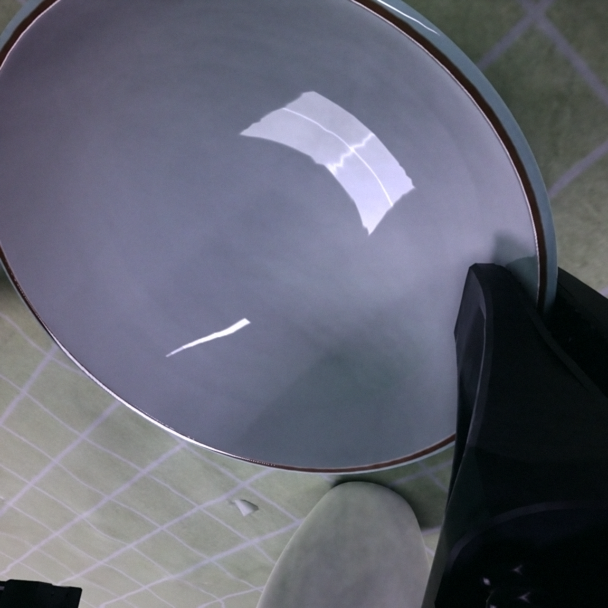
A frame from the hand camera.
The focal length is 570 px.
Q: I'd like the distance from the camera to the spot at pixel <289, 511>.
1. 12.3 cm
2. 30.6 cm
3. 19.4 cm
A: 2
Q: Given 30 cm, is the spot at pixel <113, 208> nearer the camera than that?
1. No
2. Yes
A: 2
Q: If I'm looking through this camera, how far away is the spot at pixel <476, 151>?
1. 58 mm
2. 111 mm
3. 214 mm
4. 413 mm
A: 2
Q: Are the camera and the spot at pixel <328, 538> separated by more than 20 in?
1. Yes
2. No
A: 2
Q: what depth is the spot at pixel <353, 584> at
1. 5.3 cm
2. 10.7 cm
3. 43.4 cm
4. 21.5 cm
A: 4
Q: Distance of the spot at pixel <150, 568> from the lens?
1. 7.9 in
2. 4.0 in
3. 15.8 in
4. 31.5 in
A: 3
